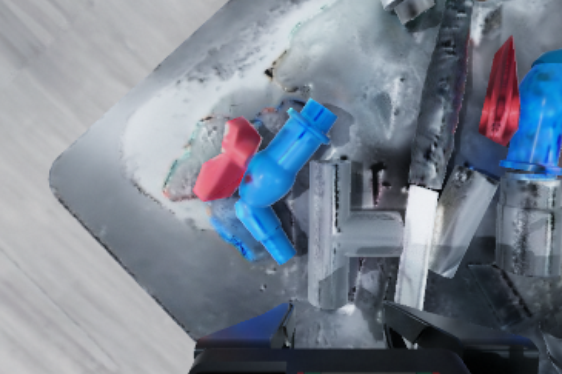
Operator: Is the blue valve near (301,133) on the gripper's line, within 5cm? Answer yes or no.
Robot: No.
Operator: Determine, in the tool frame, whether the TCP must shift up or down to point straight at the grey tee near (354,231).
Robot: You'd move up.
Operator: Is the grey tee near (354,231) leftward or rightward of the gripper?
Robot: For the grey tee near (354,231), it's right.
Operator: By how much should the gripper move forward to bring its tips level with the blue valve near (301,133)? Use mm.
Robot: 29mm more.
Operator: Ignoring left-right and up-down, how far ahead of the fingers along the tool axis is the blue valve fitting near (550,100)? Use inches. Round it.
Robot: 1in in the pointing direction.
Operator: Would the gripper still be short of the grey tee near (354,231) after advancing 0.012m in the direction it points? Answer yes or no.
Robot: Yes.
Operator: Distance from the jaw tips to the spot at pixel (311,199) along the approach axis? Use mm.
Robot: 36mm ahead.
